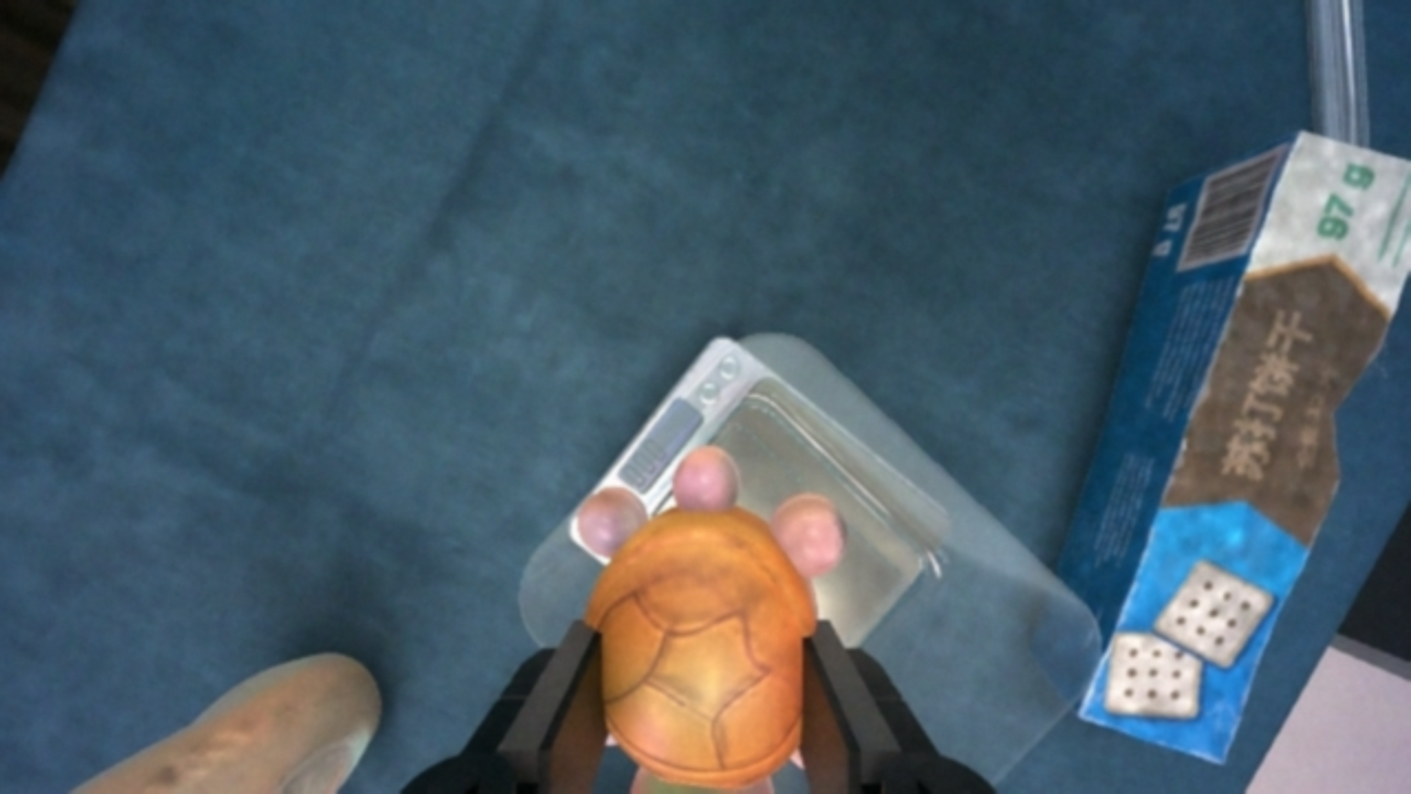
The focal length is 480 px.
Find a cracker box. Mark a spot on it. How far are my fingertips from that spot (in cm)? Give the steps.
Where the fingertips would meet: at (701, 684), depth ~ 9.0 cm
Cracker box: at (1220, 325), depth ~ 15.9 cm
Forward = object depth - fingertip depth = 15.9 - 9.0 = 6.9 cm
Right of the fingertips ~ 17.0 cm
Down from the fingertips ~ -7.7 cm
Distance = sqrt(forward**2 + right**2 + down**2) = sqrt(6.9**2 + 17.0**2 + (-7.7)**2) = 19.9 cm
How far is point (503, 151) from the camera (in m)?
0.200
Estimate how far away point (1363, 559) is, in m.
0.209
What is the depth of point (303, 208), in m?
0.200
